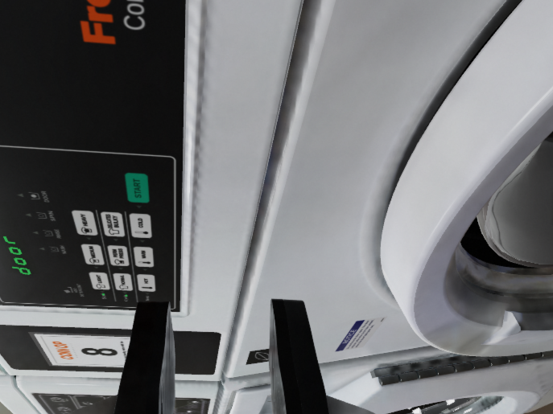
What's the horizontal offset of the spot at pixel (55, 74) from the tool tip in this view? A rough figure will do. 0.07 metres left.
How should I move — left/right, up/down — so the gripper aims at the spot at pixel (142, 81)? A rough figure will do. 0.03 metres left; 0.02 metres up.
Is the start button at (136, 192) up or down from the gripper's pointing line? Down.
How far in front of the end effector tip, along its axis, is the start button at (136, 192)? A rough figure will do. 0.14 metres.
